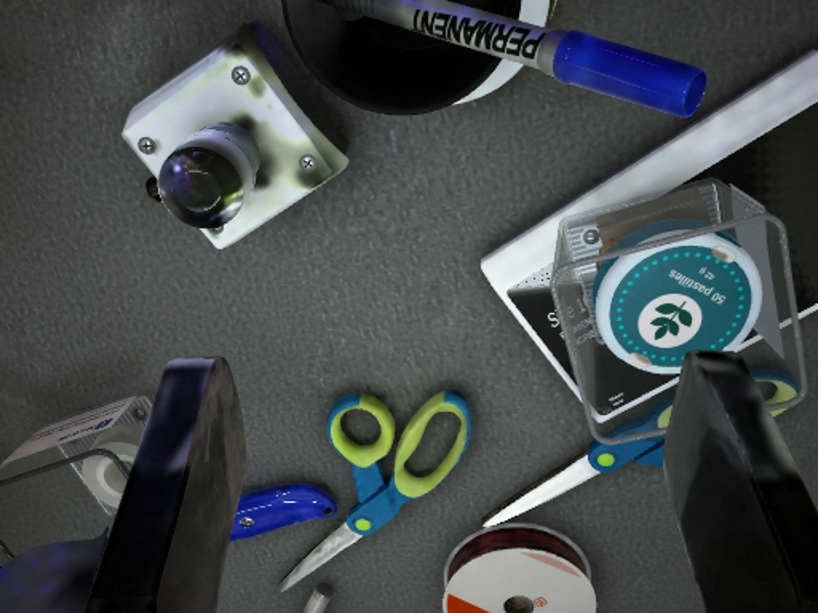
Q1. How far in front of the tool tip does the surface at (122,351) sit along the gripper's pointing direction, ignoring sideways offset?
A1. 32 centimetres.

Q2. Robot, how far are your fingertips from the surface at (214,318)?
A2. 41 centimetres.

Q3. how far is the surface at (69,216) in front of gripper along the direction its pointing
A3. 33 centimetres.

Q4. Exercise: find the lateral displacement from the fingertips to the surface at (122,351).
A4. Left by 18 centimetres.

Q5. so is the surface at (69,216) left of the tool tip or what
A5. Yes.

